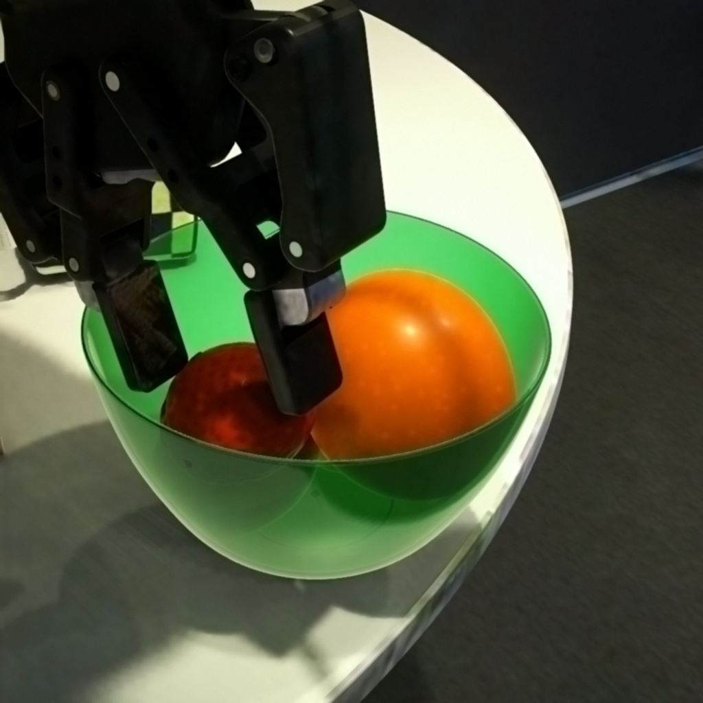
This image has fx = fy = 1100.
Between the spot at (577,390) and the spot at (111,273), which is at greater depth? The farther one is the spot at (577,390).
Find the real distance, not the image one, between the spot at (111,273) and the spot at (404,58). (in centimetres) Looks like 49.6 centimeters.
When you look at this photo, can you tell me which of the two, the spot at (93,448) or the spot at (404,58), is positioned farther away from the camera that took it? The spot at (404,58).
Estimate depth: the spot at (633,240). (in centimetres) It's about 207.7 centimeters away.
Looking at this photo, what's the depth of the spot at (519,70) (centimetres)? Somewhere near 192.3 centimeters.
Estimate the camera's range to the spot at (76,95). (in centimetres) Estimated at 28.8 centimeters.
